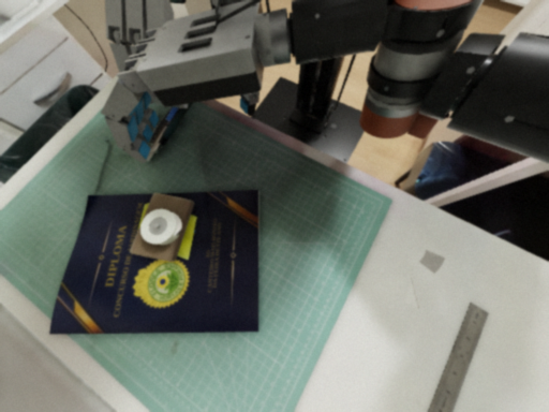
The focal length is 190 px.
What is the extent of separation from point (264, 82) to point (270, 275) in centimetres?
158.1

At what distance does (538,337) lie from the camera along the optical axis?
27.0 centimetres

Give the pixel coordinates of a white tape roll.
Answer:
[162,223]

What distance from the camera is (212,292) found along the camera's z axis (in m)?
0.291

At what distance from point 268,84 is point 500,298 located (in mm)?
1639

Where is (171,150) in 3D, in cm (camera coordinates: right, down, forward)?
(-20.6, -11.0, 37.2)

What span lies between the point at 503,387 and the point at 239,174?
1.634ft

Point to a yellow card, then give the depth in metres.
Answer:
(190, 232), 0.317 metres

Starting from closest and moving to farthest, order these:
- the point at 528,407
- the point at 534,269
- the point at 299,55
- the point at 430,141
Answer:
the point at 299,55 < the point at 528,407 < the point at 534,269 < the point at 430,141

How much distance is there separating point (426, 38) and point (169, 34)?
24.4cm

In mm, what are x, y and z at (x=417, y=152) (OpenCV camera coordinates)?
(956, -354, 1250)

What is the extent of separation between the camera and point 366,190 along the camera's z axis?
336mm

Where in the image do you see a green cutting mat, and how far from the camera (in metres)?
[342,220], 0.323 metres

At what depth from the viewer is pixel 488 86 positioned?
150mm

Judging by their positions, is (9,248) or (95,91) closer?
(9,248)

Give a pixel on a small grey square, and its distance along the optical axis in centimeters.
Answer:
[434,265], 28.9 centimeters

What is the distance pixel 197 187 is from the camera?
34.9 centimetres

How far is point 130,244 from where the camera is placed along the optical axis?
31.5 centimetres

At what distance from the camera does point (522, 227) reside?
0.719 meters

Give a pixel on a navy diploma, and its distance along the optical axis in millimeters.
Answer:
(106,234), 321 millimeters

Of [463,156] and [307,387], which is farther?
[463,156]

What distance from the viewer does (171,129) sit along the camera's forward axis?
1.215 ft

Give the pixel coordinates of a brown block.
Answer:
(146, 249)
